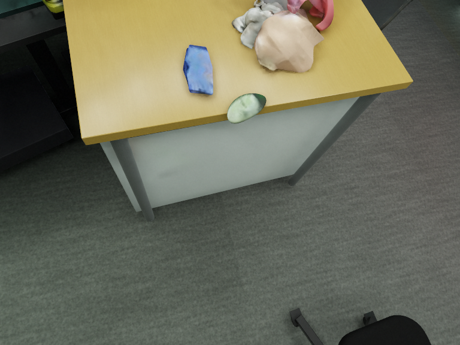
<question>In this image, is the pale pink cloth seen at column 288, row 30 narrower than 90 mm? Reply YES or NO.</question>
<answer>NO</answer>
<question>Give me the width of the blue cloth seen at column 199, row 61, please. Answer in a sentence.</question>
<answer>My estimate is 76 mm.</answer>
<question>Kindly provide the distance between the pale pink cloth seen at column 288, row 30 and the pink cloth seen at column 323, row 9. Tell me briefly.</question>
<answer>Roughly 194 mm in a straight line.</answer>
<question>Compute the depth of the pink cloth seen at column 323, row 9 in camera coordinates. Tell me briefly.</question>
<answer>Maybe 882 mm.</answer>
